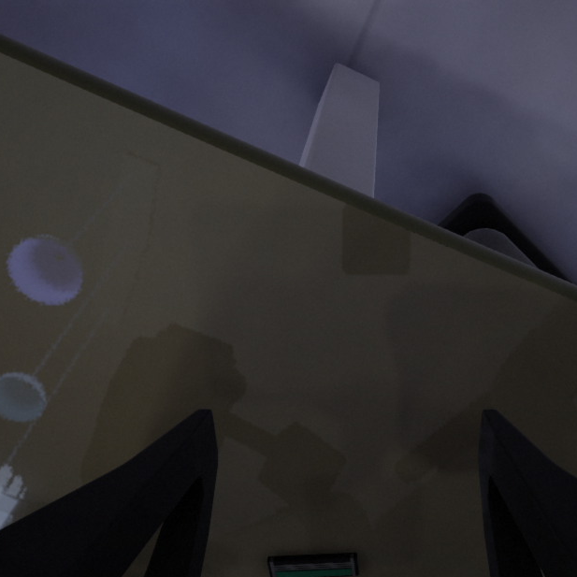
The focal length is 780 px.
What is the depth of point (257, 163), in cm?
25.0
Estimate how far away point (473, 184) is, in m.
1.031
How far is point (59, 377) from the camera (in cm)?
29.2
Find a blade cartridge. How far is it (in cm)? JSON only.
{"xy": [296, 566], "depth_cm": 33.6}
